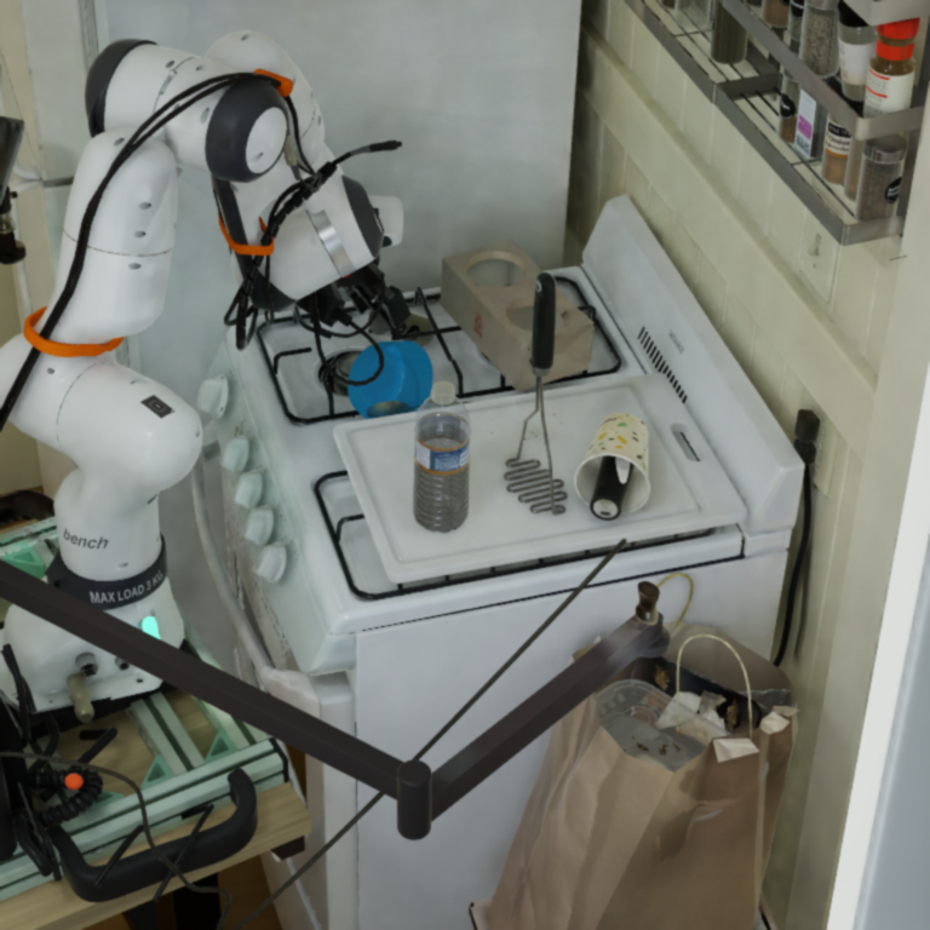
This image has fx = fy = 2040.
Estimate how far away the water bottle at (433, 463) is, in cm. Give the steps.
Real size ≈ 6.4 cm
Edge pixels: (414, 463), (469, 465)
Size in the image = √((469 - 414)² + (465 - 463)²) = 55 px
Distance = focal length · real size / size in the image = 2040 · 6.4 / 55 = 237.4 cm
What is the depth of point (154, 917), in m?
2.951
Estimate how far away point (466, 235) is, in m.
2.874
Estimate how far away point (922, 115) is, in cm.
201.2
